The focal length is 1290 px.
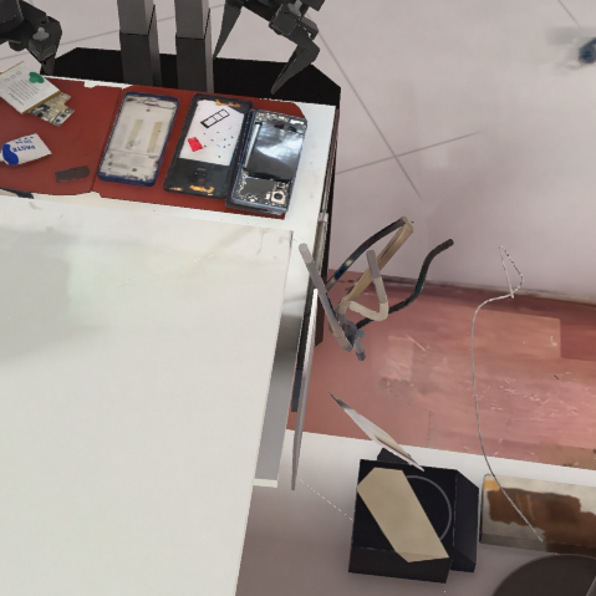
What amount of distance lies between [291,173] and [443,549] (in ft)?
1.701

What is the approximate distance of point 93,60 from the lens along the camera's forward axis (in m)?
2.632

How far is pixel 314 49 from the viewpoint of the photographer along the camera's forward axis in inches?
63.84

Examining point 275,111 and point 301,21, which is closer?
point 301,21

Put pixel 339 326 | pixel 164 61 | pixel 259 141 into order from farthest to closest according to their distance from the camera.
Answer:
pixel 164 61
pixel 259 141
pixel 339 326

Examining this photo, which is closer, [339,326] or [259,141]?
[339,326]

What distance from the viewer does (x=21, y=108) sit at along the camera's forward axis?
174.9cm

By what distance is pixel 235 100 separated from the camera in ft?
5.823

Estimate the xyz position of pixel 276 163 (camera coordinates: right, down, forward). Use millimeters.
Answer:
(-28, -175, 1690)

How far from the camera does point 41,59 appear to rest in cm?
161.8

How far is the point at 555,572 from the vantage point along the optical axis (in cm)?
165.9

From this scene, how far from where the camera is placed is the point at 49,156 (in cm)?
171.0

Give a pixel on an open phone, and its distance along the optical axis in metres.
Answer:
(270, 171), 1.681 metres

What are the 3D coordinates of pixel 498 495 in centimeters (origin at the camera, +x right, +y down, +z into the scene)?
(26.7, 26.3, 171.1)

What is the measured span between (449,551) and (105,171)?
0.659 metres

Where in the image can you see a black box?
(418, 538)

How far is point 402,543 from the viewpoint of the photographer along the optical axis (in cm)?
162.2

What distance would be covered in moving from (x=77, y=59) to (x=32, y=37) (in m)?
1.039
